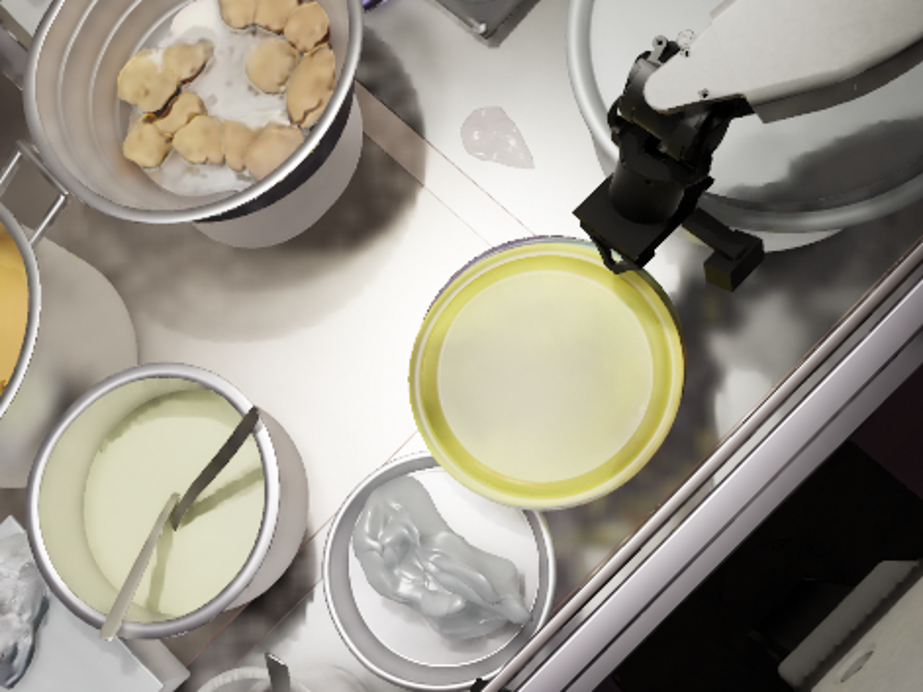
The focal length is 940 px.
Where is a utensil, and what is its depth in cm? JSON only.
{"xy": [116, 618], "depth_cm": 91.3}
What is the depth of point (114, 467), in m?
1.043
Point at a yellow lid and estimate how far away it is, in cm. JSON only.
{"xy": [588, 369], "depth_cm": 87.9}
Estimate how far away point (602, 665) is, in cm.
85.4
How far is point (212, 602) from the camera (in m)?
0.892
